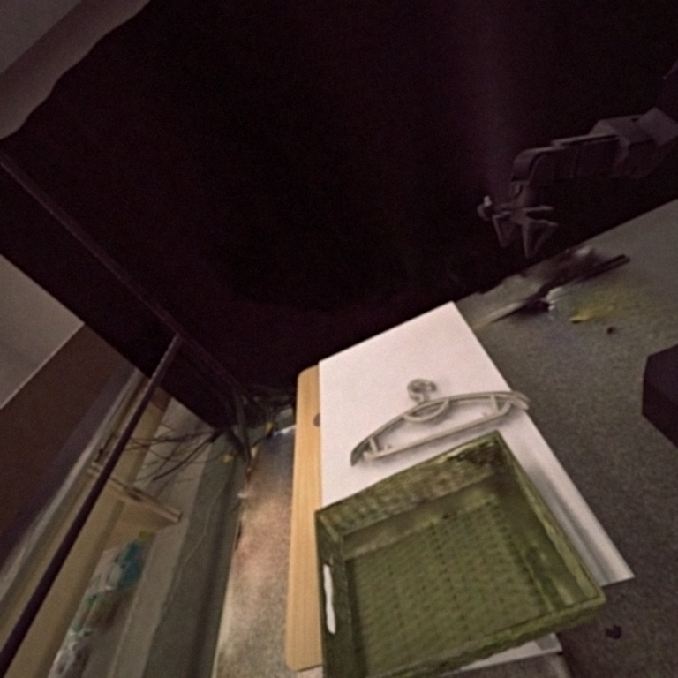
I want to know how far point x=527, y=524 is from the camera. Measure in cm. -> 58.4 cm
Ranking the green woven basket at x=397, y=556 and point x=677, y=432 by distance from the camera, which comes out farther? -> Point x=677, y=432
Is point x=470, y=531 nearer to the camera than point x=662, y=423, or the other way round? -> Point x=470, y=531
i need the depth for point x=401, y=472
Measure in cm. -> 63.1 cm
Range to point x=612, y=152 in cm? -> 71.7 cm
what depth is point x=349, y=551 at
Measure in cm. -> 69.9 cm
